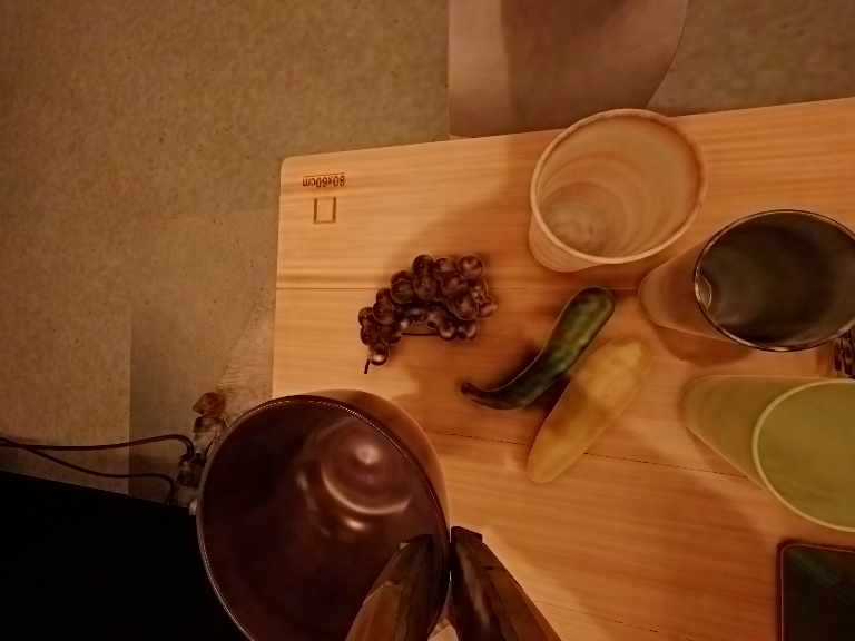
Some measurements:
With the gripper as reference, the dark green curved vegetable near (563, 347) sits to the right.
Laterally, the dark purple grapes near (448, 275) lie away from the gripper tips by one centimetre right.
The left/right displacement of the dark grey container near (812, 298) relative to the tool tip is twenty-two centimetres right.
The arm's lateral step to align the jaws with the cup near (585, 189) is thirteen centimetres right.
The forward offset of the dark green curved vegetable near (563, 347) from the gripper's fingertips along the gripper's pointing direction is seven centimetres.
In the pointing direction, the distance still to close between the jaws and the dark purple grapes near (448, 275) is nine centimetres.
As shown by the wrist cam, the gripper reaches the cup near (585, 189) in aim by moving up.
